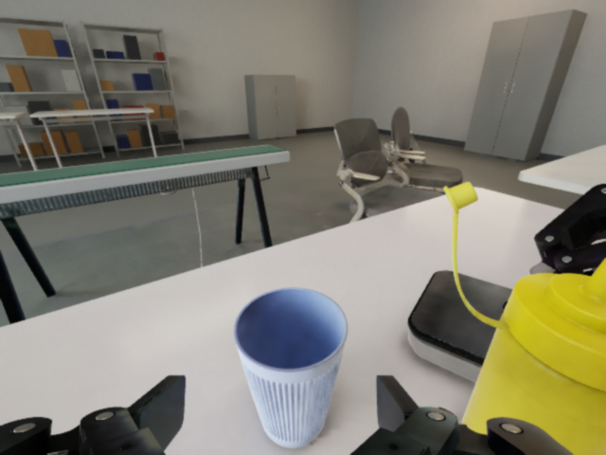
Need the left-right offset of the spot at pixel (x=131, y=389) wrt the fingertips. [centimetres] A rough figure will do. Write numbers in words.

Left by sixteen centimetres

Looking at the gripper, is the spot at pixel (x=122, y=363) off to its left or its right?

Left

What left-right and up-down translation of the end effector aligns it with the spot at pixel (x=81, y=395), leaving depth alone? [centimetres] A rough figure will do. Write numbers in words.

Left by twenty centimetres / down by six centimetres

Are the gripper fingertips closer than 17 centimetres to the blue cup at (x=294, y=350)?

Yes

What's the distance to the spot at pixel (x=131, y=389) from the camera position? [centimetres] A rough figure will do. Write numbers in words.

Twenty-eight centimetres

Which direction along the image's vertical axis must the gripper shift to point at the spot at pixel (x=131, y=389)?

Down

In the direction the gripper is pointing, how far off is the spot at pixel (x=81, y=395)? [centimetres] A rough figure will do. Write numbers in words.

Fourteen centimetres

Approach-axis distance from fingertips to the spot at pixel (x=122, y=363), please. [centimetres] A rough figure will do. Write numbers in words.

Seventeen centimetres

